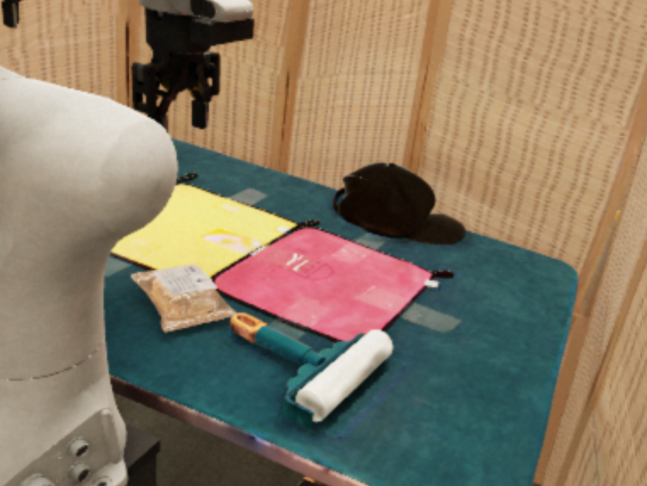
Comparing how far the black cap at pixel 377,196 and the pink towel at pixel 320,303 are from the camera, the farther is the black cap.
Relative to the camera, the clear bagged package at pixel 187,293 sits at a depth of 36.1 in.
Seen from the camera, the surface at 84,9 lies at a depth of 70.4 in.
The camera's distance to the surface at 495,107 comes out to 51.1 in.
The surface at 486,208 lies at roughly 55.2 in from the camera.
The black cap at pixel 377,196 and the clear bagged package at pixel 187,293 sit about 17.5 in from each other.
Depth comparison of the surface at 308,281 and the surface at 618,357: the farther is the surface at 308,281.
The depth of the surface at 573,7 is 45.3 in.
